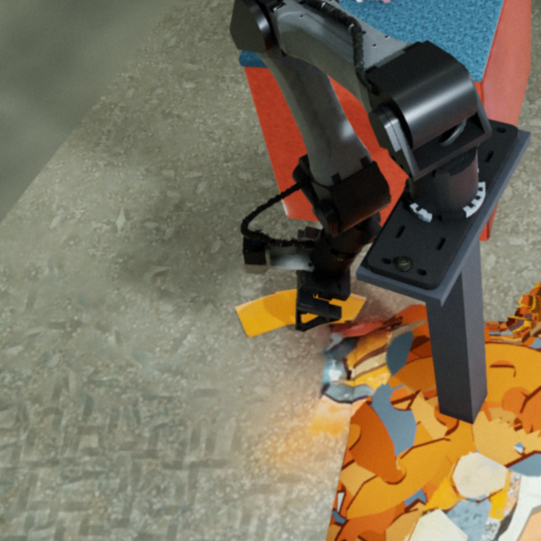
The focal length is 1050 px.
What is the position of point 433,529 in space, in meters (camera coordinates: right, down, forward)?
(0.190, 0.301, 1.216)

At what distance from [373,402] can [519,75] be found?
53.4 centimetres

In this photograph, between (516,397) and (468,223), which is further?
(516,397)

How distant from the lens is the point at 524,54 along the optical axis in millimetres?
1547

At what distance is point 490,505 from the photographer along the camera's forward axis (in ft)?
4.000

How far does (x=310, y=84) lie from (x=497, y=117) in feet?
1.064

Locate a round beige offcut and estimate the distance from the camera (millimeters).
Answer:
(476, 476), 1238 millimeters

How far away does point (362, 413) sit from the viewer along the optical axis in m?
1.336

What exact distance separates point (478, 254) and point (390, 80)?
0.246 meters

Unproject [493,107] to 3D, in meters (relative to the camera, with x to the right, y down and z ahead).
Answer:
(0.282, -0.205, 1.343)

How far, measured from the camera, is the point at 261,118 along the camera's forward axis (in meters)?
1.397

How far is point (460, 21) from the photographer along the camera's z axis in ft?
4.193

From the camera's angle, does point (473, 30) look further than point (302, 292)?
No

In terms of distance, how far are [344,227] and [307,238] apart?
15.5cm

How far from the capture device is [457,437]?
1277 millimetres

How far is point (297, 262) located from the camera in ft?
4.474

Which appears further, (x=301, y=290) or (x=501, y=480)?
(x=301, y=290)

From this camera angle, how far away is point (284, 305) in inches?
57.88
